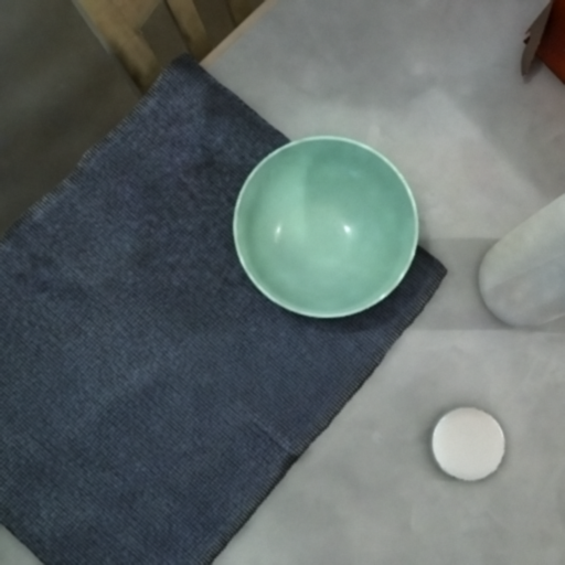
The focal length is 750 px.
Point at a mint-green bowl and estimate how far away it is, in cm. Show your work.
Position in the image: (308, 249)
Endpoints: (260, 161), (390, 291)
Apparent size = sqrt((390 - 260)^2 + (291 - 161)^2) = 184 px
True size ≈ 15.1 cm
Distance = focal length * true size / apparent size = 750 * 15.1 / 184 = 61.5 cm
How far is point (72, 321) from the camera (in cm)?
67.1
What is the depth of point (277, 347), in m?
0.665
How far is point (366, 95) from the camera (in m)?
0.699
